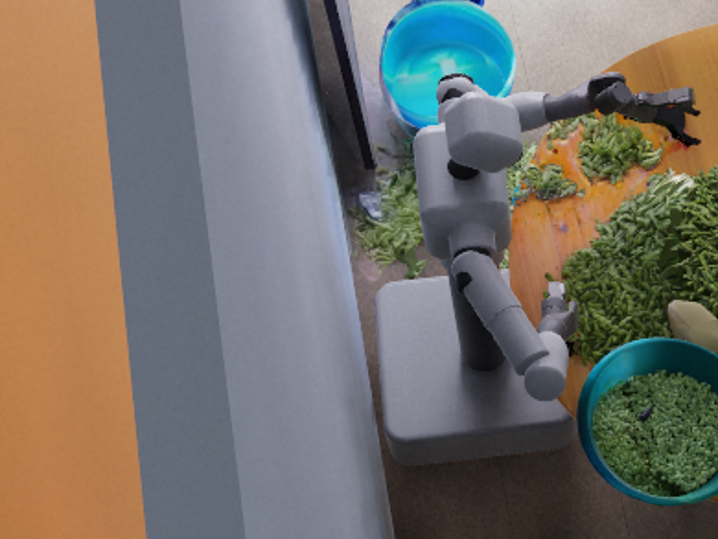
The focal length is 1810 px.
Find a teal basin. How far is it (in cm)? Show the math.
Position in the image: (685, 420)
Endpoints: (641, 500), (693, 344)
Size in pixels = √((693 − 641)² + (500 − 344)²) = 164 px
Real size ≈ 39.8 cm
Distance = focal length × real size ÷ size in pixels = 1810 × 39.8 ÷ 164 = 439.3 cm
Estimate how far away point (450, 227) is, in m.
3.971
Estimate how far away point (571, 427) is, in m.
4.927
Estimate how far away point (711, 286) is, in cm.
439.7
